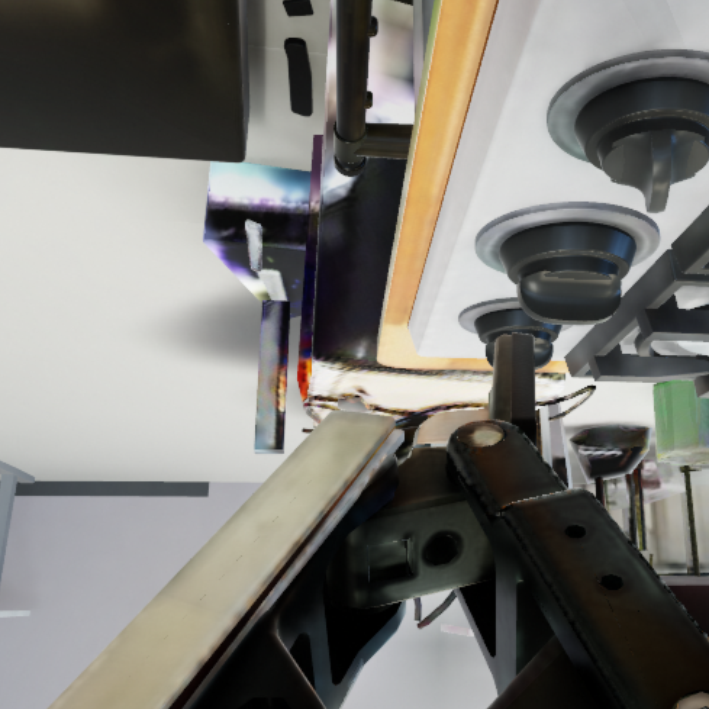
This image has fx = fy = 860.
i need the depth for the stove knob located at 628,125
Give it in centimetres.

Roughly 18.1 centimeters

Where along the depth axis is the surface at 690,77, counting from the camera (centimetres)?

Roughly 17.5 centimeters

Work out how far the surface at 152,92 is from the camera's viewpoint. Give it in centimetres.

Roughly 109.2 centimeters

